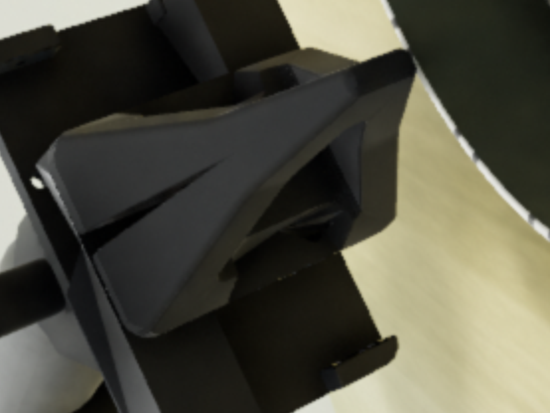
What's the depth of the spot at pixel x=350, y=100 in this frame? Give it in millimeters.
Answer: 227
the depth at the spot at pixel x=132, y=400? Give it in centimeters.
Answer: 28.9
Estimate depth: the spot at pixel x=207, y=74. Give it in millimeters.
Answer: 310
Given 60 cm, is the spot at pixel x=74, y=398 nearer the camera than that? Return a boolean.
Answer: True
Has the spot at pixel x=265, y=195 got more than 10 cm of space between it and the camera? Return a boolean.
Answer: True
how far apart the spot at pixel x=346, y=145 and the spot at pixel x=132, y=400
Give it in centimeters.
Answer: 7.2
